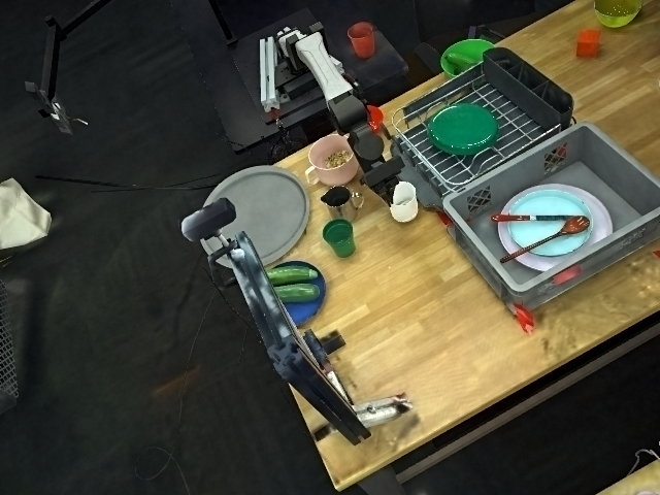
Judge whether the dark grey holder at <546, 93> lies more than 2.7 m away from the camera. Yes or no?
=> no
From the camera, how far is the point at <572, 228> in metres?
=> 1.30 m
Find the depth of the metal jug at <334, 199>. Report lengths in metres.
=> 1.50 m
